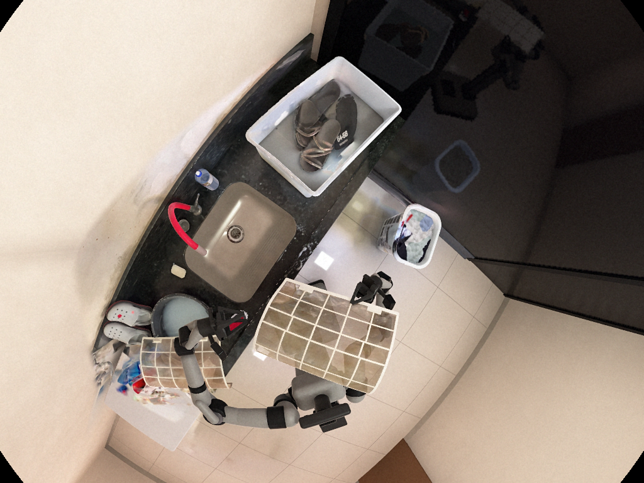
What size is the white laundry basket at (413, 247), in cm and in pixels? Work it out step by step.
Physical span ≈ 40.7 cm
Edge pixels: (399, 262), (420, 204)
Apparent span = √((420 − 399)² + (262 − 204)²) = 62 px
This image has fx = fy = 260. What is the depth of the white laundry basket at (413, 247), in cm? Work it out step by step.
Depth = focal length × physical span / apparent span = 260 × 40.7 / 62 = 170.7 cm
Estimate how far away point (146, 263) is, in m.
1.01
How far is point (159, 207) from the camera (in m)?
0.91
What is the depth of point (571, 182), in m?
0.71
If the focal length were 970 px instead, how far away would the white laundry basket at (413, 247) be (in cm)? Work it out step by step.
Depth = focal length × physical span / apparent span = 970 × 40.7 / 62 = 636.8 cm
